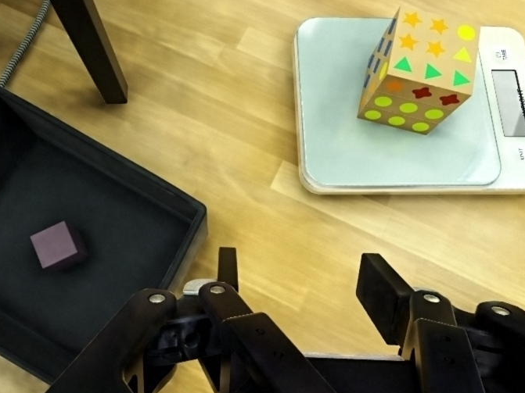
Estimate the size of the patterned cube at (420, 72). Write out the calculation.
Real size ≈ 8.1 cm
Endpoints: (368, 59), (473, 85)
Size in pixels = √((473 - 368)² + (85 - 59)²) = 108 px
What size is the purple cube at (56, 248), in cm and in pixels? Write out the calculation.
Real size ≈ 3.3 cm
Endpoints: (38, 257), (81, 237)
Size in pixels = √((81 - 38)² + (257 - 237)²) = 47 px
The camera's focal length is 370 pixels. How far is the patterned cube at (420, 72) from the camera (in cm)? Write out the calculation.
Depth = focal length · real size / size in pixels = 370 · 8.1 / 108 = 27.8 cm
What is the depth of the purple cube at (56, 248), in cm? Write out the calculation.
Depth = focal length · real size / size in pixels = 370 · 3.3 / 47 = 26.0 cm
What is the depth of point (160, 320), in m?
0.10
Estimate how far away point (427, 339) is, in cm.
9.2
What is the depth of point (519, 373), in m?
0.11
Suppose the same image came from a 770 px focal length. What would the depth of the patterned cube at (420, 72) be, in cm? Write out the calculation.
Depth = focal length · real size / size in pixels = 770 · 8.1 / 108 = 57.8 cm
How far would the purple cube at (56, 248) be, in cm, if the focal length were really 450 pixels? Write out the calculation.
Depth = focal length · real size / size in pixels = 450 · 3.3 / 47 = 31.6 cm
